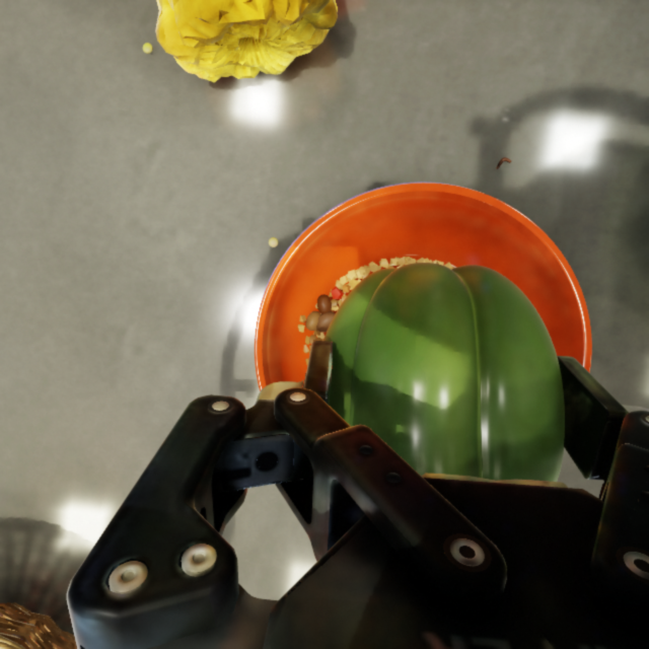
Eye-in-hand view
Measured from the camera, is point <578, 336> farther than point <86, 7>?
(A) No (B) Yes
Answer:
(A)
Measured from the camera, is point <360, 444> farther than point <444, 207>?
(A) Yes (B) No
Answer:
(B)
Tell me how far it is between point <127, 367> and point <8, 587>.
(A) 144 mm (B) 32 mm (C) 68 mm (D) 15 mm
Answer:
(A)
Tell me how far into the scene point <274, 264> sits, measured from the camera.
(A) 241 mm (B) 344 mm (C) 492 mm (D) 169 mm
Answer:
(A)
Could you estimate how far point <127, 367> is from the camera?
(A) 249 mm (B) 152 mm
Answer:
(A)
